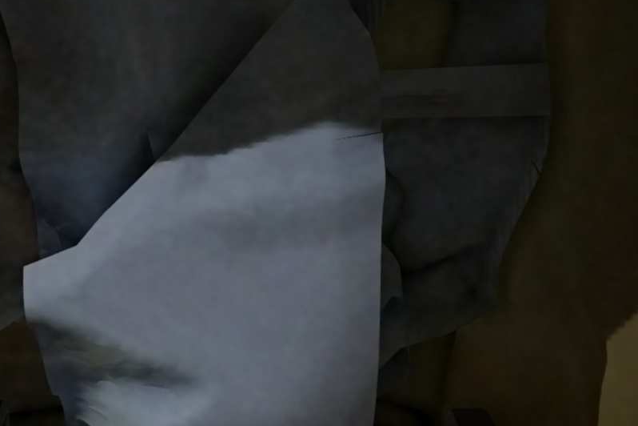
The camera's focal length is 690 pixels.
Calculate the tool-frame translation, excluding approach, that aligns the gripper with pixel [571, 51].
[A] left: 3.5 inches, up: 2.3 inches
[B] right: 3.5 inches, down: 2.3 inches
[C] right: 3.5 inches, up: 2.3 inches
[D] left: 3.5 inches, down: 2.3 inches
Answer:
C
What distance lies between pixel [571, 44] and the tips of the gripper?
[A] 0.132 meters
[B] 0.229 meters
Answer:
A
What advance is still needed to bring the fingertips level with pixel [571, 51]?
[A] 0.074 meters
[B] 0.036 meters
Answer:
A
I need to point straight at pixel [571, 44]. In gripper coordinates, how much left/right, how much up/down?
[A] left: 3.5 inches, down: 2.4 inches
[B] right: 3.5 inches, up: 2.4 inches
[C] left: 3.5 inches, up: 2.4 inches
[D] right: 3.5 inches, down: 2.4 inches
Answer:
B
